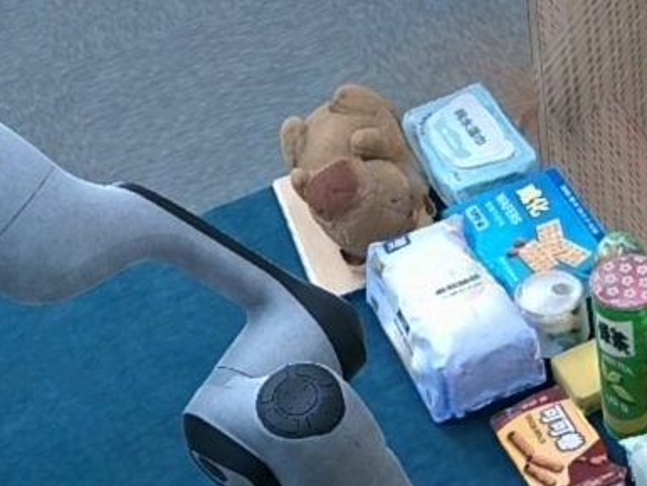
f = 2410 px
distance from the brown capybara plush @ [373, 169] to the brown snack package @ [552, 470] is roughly 0.42 m
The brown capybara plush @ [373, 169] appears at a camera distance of 2.63 m.
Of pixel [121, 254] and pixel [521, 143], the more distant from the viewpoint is pixel [521, 143].
